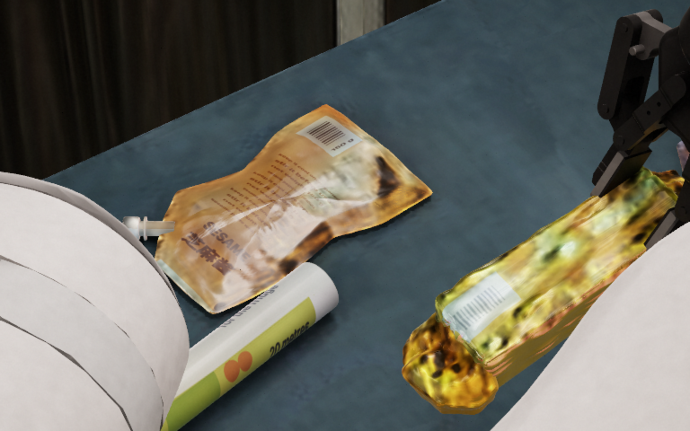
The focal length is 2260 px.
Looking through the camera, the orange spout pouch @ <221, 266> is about fifty-eight inches away.
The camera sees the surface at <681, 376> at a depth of twenty inches.
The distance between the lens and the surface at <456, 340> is forty-seven inches.
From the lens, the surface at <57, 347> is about twenty-three inches away.
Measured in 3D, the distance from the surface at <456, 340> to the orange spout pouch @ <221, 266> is thirteen inches.
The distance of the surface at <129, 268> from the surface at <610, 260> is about twenty-four inches.
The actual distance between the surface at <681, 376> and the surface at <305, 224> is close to forty inches.
